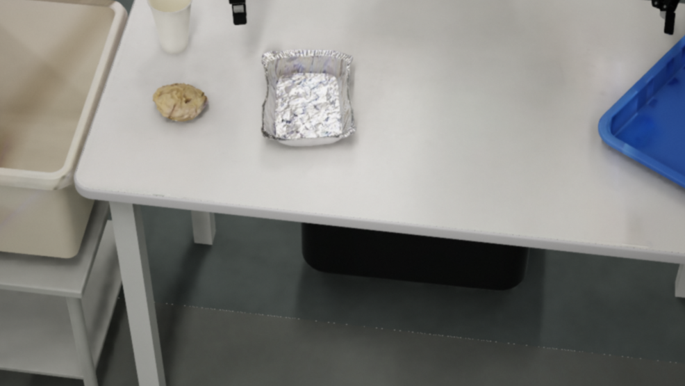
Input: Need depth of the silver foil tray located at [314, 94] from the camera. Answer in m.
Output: 2.67
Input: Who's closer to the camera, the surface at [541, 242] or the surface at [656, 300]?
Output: surface at [541, 242]
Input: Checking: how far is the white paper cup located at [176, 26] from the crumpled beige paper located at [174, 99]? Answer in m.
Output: 0.15
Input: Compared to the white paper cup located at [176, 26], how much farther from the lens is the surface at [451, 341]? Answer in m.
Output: 0.57
